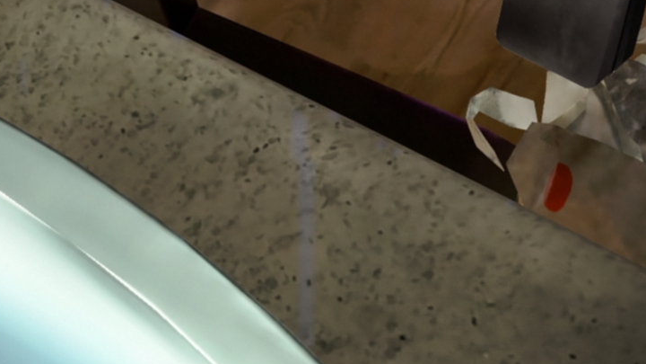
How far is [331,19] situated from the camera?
1632 mm

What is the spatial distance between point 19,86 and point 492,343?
0.248 m

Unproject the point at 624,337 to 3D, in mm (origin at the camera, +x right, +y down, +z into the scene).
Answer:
(124, 64, 536)

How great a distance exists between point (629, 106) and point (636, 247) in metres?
0.162

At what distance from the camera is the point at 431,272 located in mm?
554

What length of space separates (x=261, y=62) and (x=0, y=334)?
1.312 meters

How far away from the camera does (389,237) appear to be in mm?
563

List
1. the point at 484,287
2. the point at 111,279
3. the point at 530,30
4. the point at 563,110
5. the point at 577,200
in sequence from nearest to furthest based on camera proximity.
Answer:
the point at 111,279 < the point at 530,30 < the point at 484,287 < the point at 577,200 < the point at 563,110

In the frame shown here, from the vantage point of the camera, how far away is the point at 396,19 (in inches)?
63.98

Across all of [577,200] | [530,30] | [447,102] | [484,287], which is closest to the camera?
[530,30]

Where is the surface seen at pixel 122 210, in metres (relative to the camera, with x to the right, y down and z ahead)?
(-0.018, 0.003, 0.121)

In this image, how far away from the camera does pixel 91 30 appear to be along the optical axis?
0.619 metres

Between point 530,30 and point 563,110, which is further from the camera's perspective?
point 563,110

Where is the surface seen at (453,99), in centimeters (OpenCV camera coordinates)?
(15.7, -10.0, 157.1)

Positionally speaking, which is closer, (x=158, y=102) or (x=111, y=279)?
(x=111, y=279)

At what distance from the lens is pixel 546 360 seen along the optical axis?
53.4 cm

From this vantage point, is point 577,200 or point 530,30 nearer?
point 530,30

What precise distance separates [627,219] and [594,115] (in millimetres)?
135

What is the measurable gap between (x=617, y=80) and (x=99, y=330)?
1088mm

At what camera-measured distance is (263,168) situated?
0.581m

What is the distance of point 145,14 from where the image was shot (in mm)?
1447

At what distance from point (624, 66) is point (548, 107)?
0.129 m

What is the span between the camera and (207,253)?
566 mm
